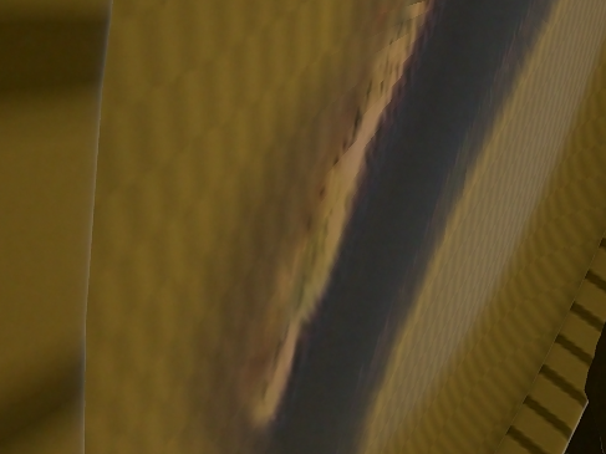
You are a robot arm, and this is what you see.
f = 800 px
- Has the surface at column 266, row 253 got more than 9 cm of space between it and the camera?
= yep
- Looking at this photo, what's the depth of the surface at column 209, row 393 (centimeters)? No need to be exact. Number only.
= 17
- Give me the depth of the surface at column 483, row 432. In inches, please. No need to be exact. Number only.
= 14
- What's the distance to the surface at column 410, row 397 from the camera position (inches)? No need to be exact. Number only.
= 12
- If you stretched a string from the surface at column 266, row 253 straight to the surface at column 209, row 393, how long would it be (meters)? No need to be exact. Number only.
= 0.03
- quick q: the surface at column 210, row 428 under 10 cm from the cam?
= nope
